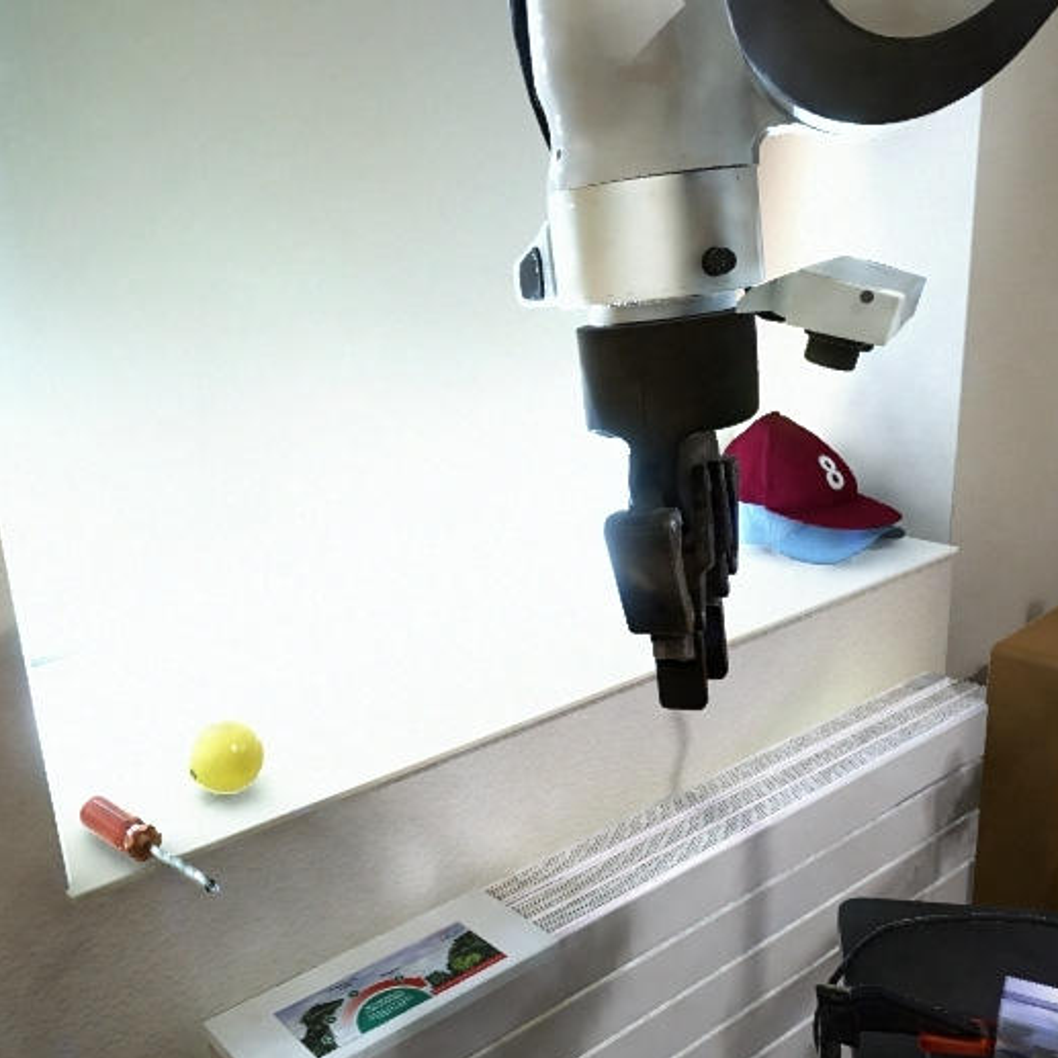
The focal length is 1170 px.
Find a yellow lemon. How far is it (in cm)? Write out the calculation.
Pixel: (226, 743)
Edge pixels: (186, 756), (263, 756)
Apparent size = 263 − 186 = 77 px
True size ≈ 6.6 cm
Distance from the camera = focal length × true size ÷ apparent size = 1170 × 6.6 ÷ 77 = 100.3 cm
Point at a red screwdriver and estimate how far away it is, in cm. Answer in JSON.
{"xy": [113, 815], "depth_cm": 95.0}
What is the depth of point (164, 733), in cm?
116.8
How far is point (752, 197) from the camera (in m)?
0.47
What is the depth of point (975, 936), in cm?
83.7
